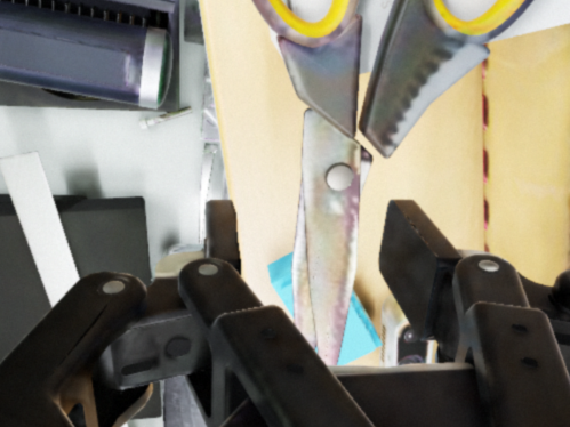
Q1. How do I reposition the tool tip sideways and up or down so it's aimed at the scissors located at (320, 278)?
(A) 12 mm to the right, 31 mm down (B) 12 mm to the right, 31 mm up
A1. A

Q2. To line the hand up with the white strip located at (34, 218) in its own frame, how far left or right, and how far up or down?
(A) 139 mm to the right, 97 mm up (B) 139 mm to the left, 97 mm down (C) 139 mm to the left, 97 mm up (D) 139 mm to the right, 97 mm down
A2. B

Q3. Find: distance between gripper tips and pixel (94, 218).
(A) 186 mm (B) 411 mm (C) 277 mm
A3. C

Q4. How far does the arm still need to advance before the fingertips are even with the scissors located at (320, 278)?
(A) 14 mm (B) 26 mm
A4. B

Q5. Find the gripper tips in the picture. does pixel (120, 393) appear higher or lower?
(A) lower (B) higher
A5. A

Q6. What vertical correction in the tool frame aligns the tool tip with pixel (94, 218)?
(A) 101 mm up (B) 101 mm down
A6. B

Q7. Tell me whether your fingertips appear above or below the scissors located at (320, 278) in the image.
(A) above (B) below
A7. A

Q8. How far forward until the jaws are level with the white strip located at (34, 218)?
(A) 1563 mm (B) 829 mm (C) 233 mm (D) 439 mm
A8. C

